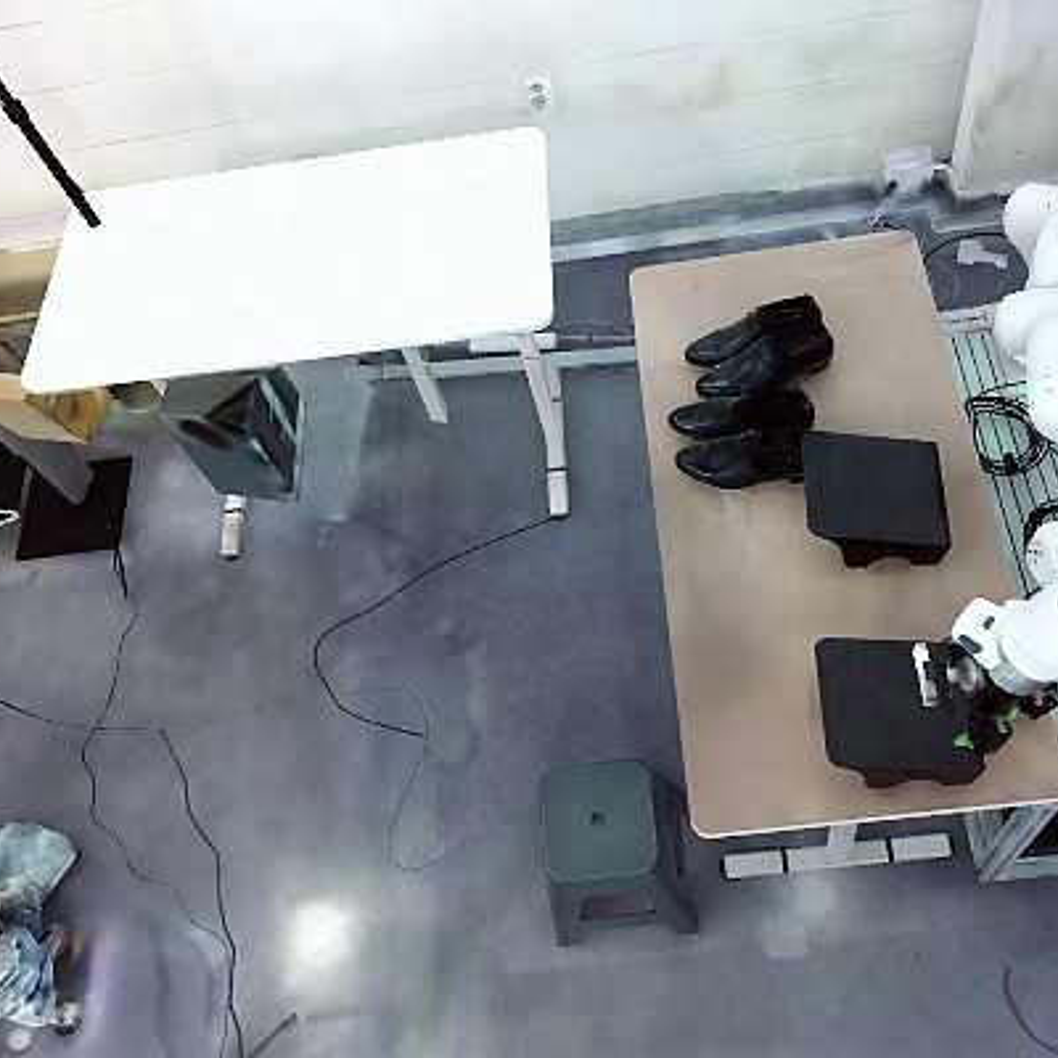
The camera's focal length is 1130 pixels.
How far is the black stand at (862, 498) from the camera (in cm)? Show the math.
Real size: about 24.9 cm
Endpoints: (806, 501), (943, 495)
Apparent size = sqrt((943 - 806)^2 + (501 - 495)^2) = 137 px
Distance from the camera = focal length * real size / apparent size = 1130 * 24.9 / 137 = 205.4 cm
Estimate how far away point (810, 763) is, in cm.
184.3
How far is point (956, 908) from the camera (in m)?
2.547
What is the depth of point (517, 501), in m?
3.213
